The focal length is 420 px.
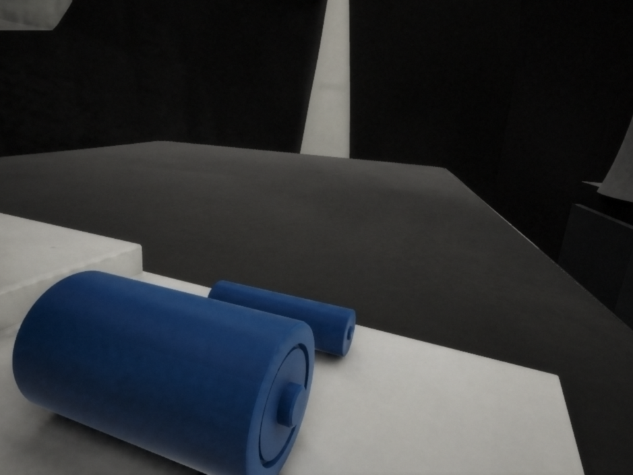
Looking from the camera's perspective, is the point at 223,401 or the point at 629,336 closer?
the point at 223,401

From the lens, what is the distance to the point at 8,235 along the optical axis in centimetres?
18.5

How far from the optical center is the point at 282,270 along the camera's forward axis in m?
0.23

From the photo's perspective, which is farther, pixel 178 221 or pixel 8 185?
pixel 8 185

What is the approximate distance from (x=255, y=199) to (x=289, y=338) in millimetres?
332

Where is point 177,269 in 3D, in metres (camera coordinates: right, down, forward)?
(-0.072, 0.017, 0.220)

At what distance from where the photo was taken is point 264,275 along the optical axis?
0.22m

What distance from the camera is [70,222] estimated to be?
28.7cm

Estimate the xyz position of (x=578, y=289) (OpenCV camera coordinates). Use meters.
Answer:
(0.146, 0.029, 0.236)

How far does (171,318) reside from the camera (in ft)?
0.28

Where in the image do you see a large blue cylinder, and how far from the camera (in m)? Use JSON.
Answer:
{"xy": [225, 358], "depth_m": 0.078}

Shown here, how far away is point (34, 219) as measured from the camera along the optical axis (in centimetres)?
28.8

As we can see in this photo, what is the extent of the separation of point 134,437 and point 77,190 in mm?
359

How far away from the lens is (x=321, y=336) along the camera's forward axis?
0.13m

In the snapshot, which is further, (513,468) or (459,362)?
(459,362)

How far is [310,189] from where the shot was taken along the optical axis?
0.48 m

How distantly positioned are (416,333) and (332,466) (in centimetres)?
8.8

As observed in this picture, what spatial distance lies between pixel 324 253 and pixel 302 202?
0.15 meters
